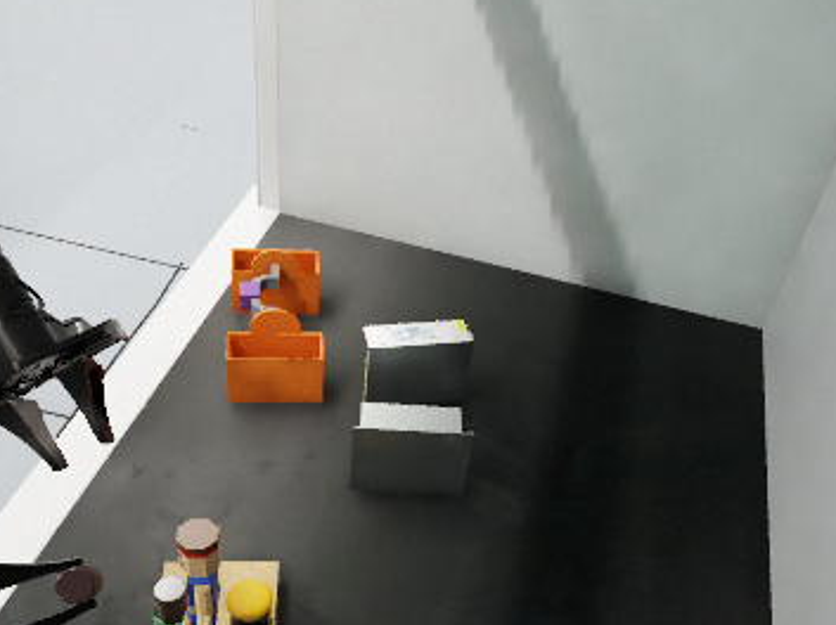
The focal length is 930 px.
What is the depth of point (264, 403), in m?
1.111
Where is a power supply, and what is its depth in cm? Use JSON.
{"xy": [394, 443], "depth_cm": 99.0}
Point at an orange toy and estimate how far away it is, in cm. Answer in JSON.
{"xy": [273, 275], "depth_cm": 115.4}
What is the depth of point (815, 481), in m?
0.971
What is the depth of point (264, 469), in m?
1.038
